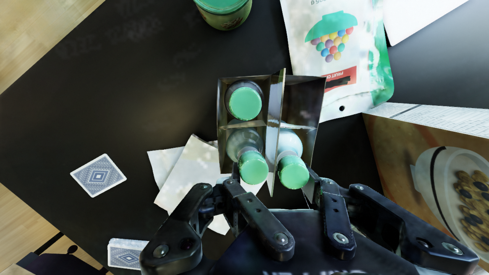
Would the single card at x=94, y=174 remain out ahead of the end effector after it moves 20 cm forward?
No
Forward gap along the gripper's pointing direction between gripper tips and the point at x=187, y=81 in centimeters?
13.5 cm
distance from camera to the point at x=73, y=33 in centimeters?
25.0 cm
Sideways adjustment for the single card at x=94, y=174 in centimeters?
31.1 cm left
Determine the left-right offset of the point at x=450, y=0 from the fingertips. Give it in centimeters.
28.8 cm right
How much does the wrist need to advance for the fingertips to be even with the point at x=450, y=0 in centimeters?
12.4 cm
